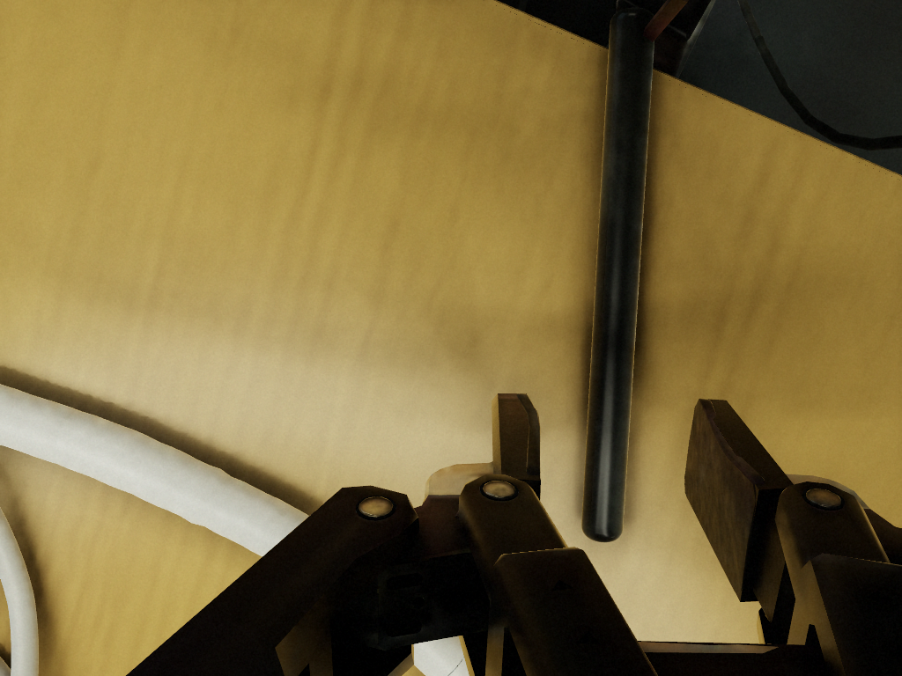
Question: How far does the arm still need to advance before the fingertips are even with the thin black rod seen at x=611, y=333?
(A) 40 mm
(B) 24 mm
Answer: B

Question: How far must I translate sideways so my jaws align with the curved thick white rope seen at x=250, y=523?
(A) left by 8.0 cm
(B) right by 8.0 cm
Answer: A

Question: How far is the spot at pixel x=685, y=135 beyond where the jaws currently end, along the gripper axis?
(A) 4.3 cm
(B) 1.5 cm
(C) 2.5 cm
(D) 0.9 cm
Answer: A

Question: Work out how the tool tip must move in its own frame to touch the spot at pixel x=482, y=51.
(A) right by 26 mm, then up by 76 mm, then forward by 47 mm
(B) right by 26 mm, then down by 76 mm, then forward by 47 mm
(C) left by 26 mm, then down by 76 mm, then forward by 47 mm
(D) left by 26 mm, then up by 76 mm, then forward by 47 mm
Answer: D

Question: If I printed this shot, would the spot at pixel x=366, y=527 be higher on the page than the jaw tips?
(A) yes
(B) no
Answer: B

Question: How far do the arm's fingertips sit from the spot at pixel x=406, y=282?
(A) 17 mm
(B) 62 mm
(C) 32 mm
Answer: B

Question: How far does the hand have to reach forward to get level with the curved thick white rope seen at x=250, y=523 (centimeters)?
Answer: 1.2 cm

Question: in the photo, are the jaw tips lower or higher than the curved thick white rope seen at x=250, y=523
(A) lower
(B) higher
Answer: B

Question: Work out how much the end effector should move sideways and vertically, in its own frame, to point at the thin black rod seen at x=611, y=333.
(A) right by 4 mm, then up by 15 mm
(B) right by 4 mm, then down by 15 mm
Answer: A

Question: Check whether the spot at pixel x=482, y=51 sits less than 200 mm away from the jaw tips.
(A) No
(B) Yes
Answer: B

